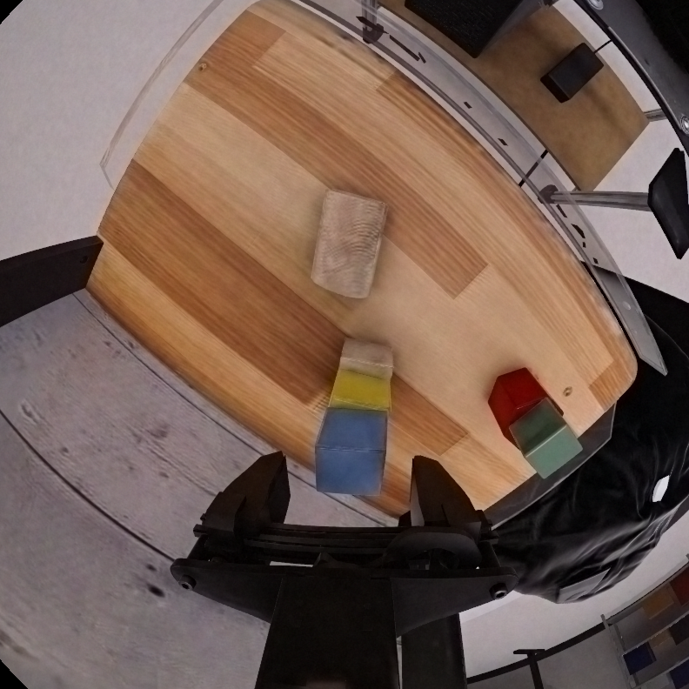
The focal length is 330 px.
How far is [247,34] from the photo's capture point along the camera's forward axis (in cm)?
13.3

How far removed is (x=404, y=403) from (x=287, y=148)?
176 mm

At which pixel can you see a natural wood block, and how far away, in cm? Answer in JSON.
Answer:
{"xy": [343, 264], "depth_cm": 15.8}

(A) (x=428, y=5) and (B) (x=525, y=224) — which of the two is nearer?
(B) (x=525, y=224)

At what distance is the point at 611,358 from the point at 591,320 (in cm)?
4.3

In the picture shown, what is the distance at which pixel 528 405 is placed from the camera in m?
0.17

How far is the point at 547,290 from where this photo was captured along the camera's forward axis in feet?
0.60

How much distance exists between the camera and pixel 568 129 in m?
0.41

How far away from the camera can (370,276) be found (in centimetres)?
16.4

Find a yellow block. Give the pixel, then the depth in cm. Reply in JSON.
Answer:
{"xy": [355, 385], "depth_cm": 16.5}

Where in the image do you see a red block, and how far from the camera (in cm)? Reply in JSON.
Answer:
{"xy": [517, 392], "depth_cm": 18.3}

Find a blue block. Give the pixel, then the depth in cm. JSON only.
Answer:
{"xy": [344, 439], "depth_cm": 13.3}

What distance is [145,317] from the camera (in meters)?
0.21

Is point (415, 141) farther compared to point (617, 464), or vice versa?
point (617, 464)

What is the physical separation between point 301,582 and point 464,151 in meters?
0.20

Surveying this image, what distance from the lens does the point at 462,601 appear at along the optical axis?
72 mm

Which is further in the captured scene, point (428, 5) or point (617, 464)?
point (428, 5)

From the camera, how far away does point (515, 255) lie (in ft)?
0.58

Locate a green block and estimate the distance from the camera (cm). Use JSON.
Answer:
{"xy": [547, 444], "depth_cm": 14.7}

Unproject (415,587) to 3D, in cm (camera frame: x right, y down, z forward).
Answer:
(1.8, 6.5, 7.1)

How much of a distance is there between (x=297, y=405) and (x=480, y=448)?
0.14 metres

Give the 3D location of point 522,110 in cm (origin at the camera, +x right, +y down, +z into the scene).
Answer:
(29.7, -40.3, 41.2)
